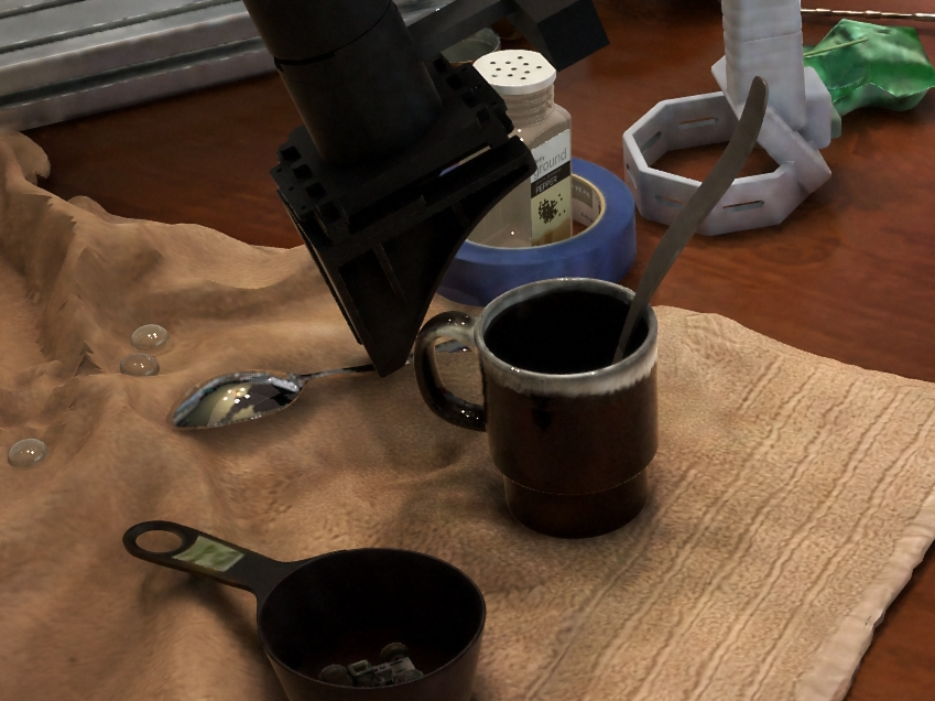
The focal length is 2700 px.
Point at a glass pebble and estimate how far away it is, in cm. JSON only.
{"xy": [32, 449], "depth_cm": 117.9}
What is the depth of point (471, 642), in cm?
100.4
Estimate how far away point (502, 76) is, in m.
1.238
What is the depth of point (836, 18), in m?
1.474
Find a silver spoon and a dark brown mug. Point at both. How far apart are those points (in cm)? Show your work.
Silver spoon: at (742, 137), depth ≈ 107.2 cm
Dark brown mug: at (565, 399), depth ≈ 106.6 cm
Difference in the image plane ≈ 12.6 cm
Depth difference = 107.2 − 106.6 = 0.6 cm
Straight-line distance = √(difference in the image plane² + depth difference²) = √(12.6² + 0.6²) = 12.6 cm
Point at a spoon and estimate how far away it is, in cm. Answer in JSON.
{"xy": [239, 395], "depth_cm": 118.5}
